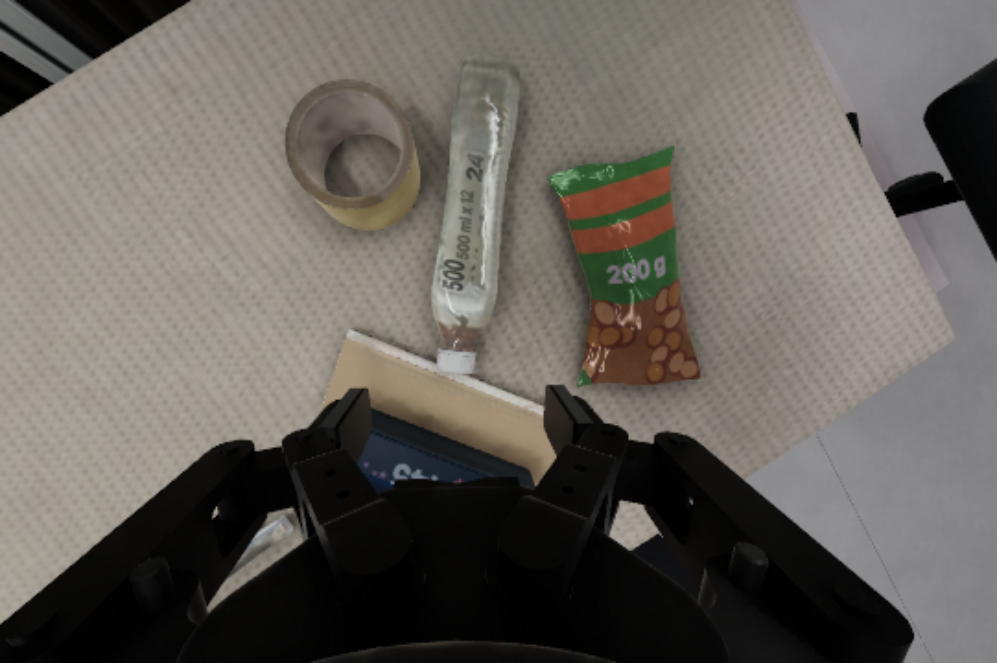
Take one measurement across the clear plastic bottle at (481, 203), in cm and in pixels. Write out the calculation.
Physical size ≈ 4.3 cm
Edge pixels: (446, 199), (503, 206)
Size in the image = √((503 − 446)² + (206 − 199)²) = 57 px
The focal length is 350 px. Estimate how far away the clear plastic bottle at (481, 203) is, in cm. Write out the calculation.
Distance from the camera = focal length × physical size ÷ size in the image = 350 × 4.3 ÷ 57 = 26.4 cm
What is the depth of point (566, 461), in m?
0.083
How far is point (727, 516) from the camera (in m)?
0.073
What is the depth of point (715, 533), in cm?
7.6
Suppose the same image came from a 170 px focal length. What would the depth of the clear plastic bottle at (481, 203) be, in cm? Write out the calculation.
Distance from the camera = focal length × physical size ÷ size in the image = 170 × 4.3 ÷ 57 = 12.8 cm
